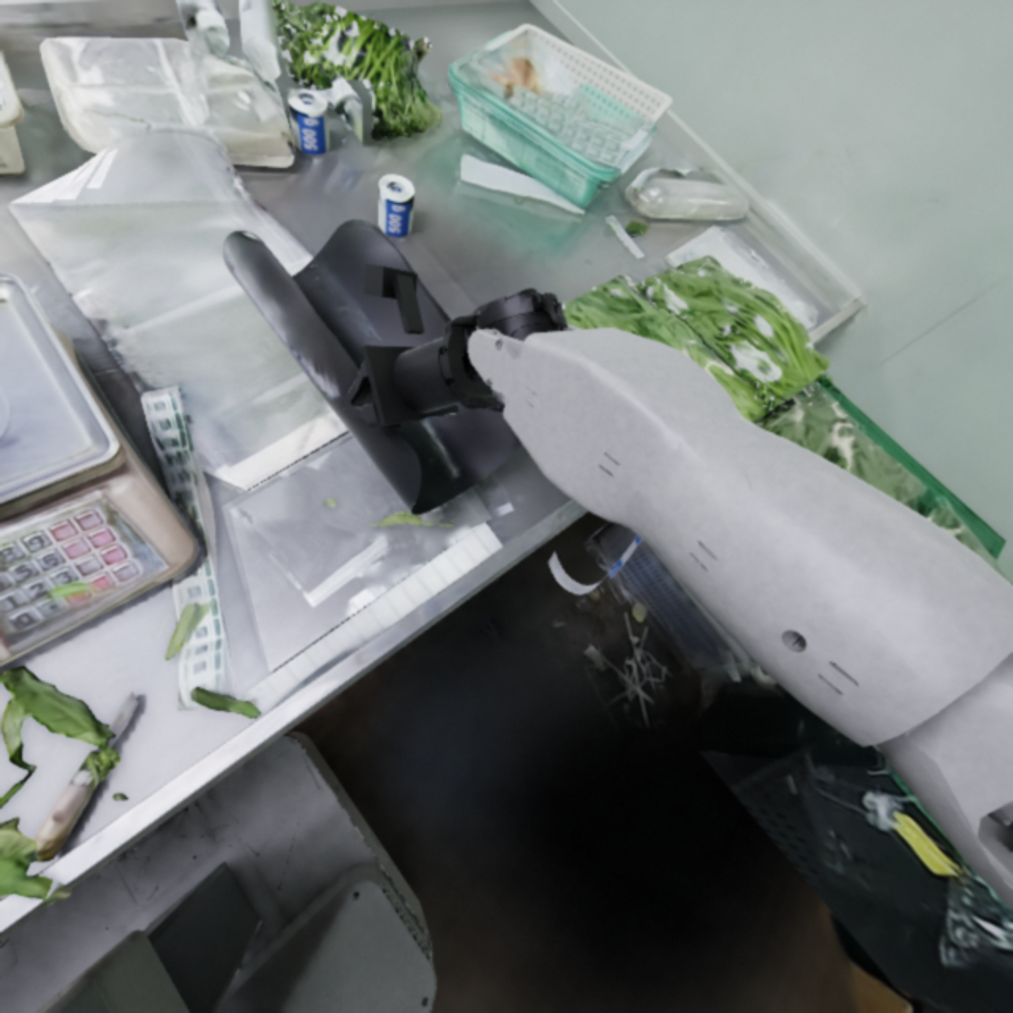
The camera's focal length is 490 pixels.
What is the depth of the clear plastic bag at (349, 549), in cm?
61.0
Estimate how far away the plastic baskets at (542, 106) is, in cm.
87.6
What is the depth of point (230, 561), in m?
0.55
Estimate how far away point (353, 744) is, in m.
1.17
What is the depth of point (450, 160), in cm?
91.1
